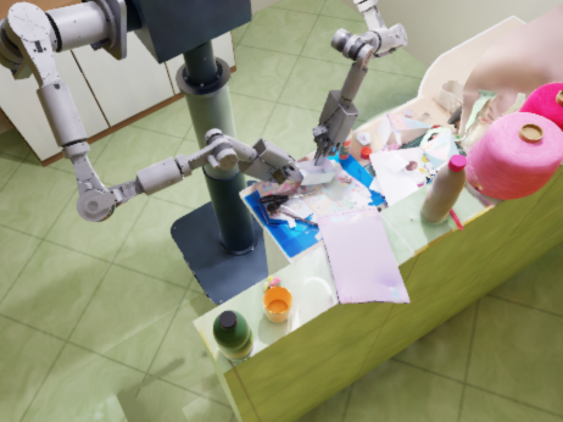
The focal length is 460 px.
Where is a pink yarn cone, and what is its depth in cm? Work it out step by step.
Pixel: (523, 168)
Opposite edges: (487, 129), (543, 185)
Apparent size = √((543 − 487)² + (185 − 129)²) = 79 px
True size ≈ 15.9 cm
Distance = focal length × true size / apparent size = 460 × 15.9 / 79 = 92.6 cm
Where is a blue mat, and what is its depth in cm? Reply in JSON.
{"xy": [291, 246], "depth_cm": 123.8}
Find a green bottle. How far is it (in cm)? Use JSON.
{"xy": [228, 340], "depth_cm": 78.1}
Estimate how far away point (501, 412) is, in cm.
193.8
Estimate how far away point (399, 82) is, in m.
2.93
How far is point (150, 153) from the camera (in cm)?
281.6
